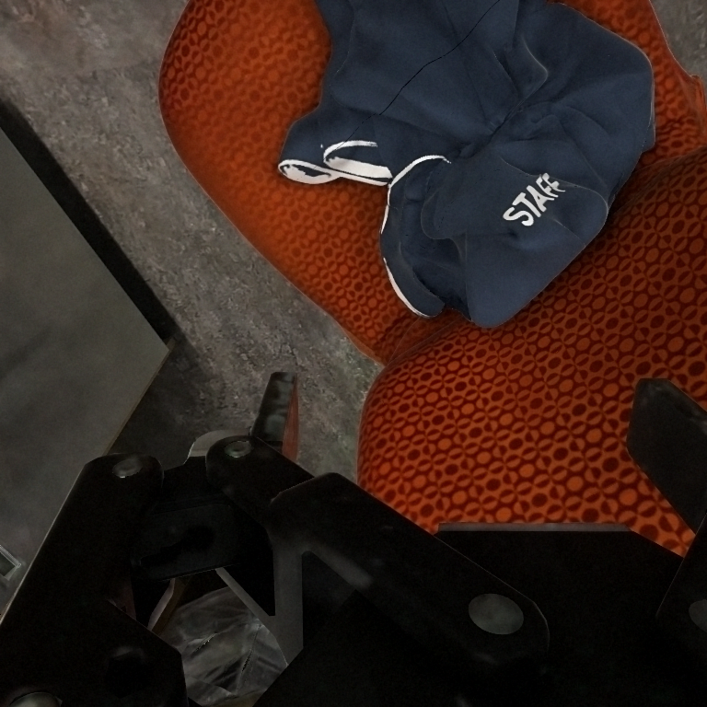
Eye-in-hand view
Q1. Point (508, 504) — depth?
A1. Close to 19.4 inches.

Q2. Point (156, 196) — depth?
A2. Close to 50.0 inches.

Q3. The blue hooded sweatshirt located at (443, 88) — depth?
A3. Close to 22.9 inches.

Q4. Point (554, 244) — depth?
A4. Close to 19.0 inches.

